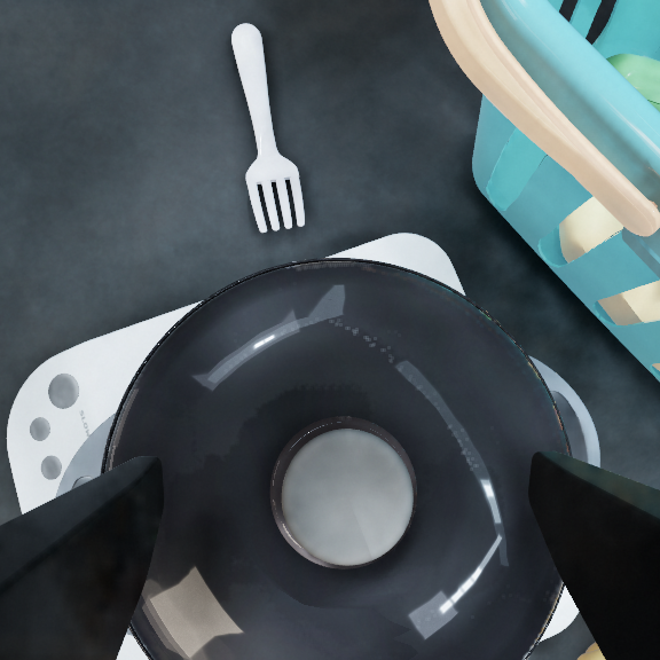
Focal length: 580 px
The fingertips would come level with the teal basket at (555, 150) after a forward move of 49 mm.
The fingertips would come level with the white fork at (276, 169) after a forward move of 170 mm.
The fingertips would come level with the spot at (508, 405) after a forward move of 30 mm.
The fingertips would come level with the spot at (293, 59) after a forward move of 200 mm.
